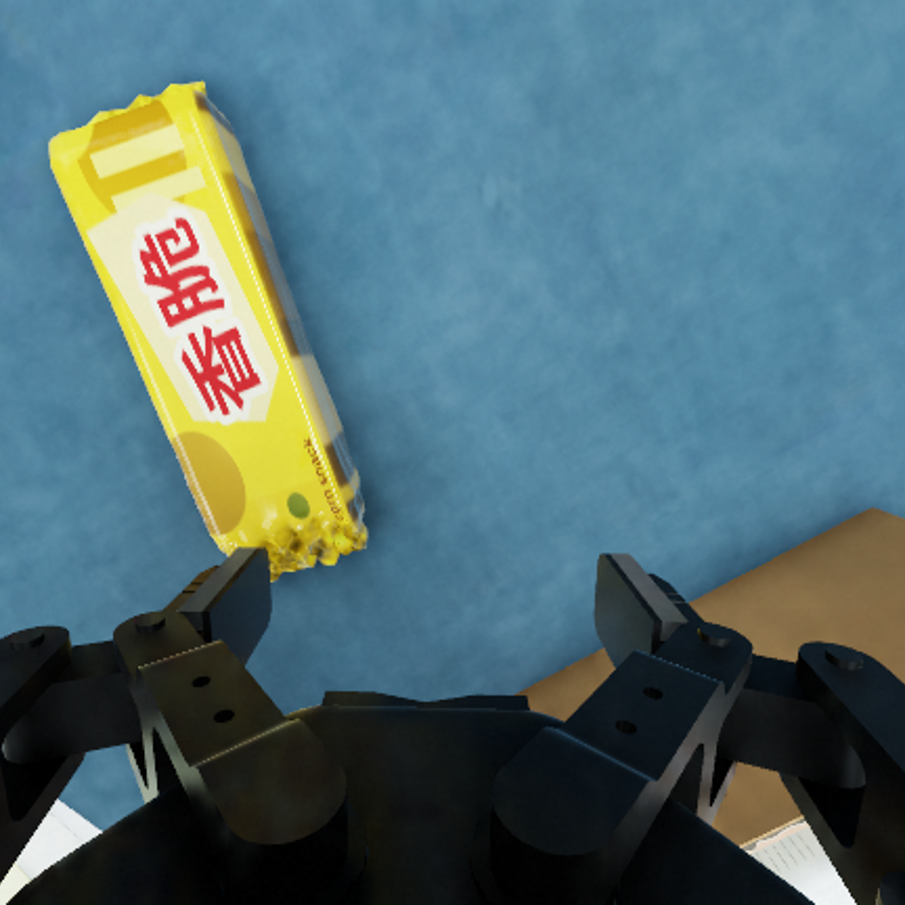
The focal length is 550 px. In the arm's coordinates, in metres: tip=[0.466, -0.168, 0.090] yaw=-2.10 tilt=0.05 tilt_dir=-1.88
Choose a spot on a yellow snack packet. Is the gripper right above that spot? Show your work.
Yellow snack packet: at (279, 491)
Spot straight below the gripper: (423, 477)
Gap right in the image ≈ -0.057 m
Gap up in the image ≈ 0.005 m (as if seen from straight overhead; perspective puts the point's pixel below the landing spot)
Image right, in the arm's axes = (cos(yaw), sin(yaw)) = (cos(-2.10), sin(-2.10)) = (-0.505, -0.863)
Image up, in the arm's axes = (-sin(yaw), cos(yaw)) = (0.863, -0.505)
Move = gap right × image right + gap up × image up = -0.057 × (-0.505, -0.863) + 0.005 × (0.863, -0.505) = (0.033, 0.047) m
New position = tip + move = (0.466, -0.168) + (0.033, 0.047) = (0.499, -0.121) m
Distance to move = √(0.033² + 0.047²) = 0.057 m
Lined up (within 0.02 m)? 0.057 ≥ 0.02, so no
